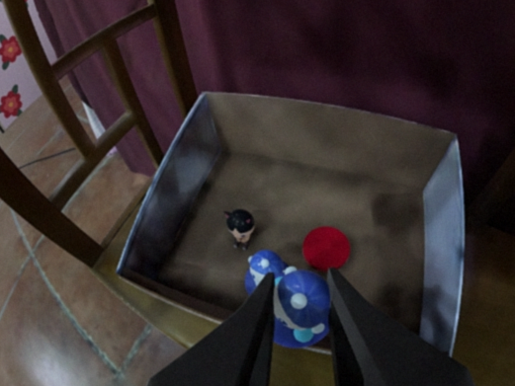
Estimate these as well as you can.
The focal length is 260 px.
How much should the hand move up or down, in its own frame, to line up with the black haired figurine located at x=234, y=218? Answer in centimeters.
3 centimeters down
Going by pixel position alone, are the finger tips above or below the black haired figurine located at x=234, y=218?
below
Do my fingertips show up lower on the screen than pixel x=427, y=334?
no
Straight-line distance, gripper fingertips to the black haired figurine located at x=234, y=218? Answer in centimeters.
approximately 12 centimeters
